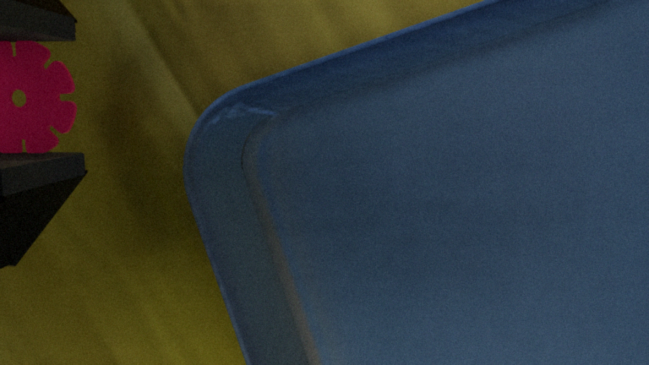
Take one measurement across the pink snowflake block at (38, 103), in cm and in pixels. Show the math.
True size ≈ 3.0 cm
Opposite edges: (38, 43), (38, 152)
Apparent size = 152 − 43 = 109 px
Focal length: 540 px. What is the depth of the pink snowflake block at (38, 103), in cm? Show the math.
Depth = focal length × true size / apparent size = 540 × 3.0 / 109 = 14.9 cm
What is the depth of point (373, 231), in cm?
19.3
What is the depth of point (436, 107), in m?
0.186
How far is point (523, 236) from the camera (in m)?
0.188
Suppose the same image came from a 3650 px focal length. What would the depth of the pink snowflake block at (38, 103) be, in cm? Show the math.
Depth = focal length × true size / apparent size = 3650 × 3.0 / 109 = 100.5 cm
